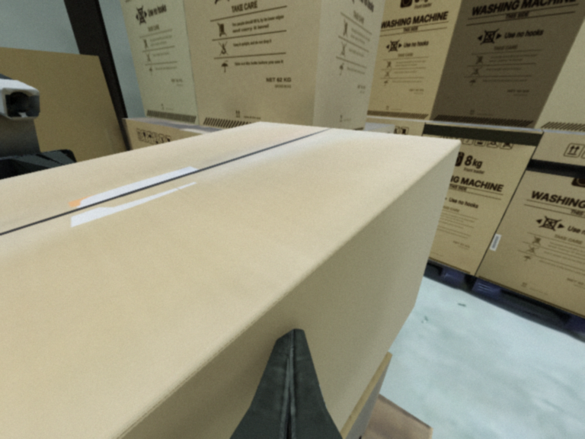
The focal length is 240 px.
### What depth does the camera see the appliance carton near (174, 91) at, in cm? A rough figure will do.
133

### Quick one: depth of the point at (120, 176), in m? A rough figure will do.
0.19

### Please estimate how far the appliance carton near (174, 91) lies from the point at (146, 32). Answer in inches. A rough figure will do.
13

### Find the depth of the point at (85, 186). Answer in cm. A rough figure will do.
18

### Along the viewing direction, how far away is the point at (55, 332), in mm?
71

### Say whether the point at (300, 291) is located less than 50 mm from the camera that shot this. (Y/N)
N

